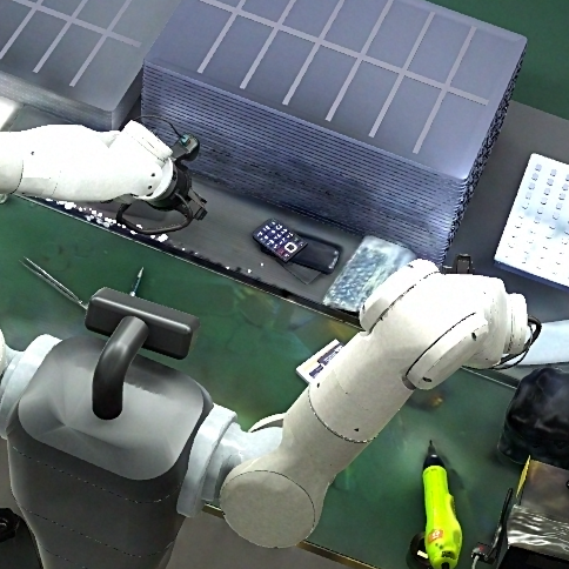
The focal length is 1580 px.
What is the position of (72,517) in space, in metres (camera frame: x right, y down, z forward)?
(-0.246, 0.270, 1.831)

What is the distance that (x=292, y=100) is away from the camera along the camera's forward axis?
7.759 ft

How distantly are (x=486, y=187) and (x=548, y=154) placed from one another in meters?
0.138

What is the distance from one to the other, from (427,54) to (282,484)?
0.938 meters

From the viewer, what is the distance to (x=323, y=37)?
8.024ft

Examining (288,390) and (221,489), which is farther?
(288,390)

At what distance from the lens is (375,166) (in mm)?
2357

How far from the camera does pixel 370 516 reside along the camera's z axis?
2249 mm

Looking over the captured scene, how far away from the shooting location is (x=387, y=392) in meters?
1.655

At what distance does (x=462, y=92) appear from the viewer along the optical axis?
240.8 centimetres

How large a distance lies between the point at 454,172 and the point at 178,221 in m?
0.456

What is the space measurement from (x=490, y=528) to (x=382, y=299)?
737 mm

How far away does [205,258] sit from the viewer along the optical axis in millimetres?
2448

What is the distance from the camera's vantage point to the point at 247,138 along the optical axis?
2423 millimetres

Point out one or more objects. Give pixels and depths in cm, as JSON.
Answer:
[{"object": "black battery cover", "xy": [323, 255], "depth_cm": 246.3}, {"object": "green electric screwdriver", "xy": [437, 510], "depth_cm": 217.8}, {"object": "white tray", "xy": [547, 263], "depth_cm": 248.3}, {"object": "black plastic bag", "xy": [551, 408], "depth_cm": 226.1}]

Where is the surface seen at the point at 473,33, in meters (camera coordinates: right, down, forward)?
(0.298, -0.396, 2.482)

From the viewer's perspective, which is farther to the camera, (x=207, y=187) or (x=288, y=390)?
(x=207, y=187)

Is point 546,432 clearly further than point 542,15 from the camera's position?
No
